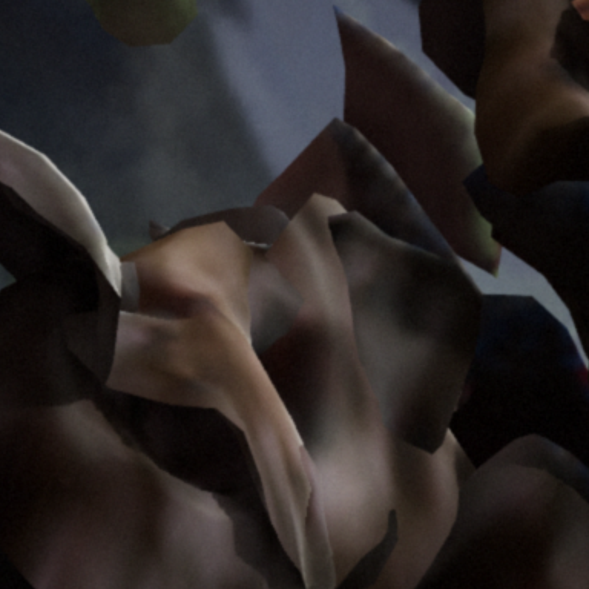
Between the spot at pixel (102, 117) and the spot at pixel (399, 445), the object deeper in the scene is the spot at pixel (102, 117).
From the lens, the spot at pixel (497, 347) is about 46 centimetres away.
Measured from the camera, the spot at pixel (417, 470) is 42 centimetres away.
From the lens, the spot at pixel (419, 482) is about 41 centimetres away.
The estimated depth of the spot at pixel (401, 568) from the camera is 41 centimetres.
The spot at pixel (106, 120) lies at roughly 55 centimetres from the camera.
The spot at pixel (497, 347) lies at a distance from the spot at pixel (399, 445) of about 5 centimetres.
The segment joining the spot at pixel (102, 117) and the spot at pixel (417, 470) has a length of 15 centimetres.
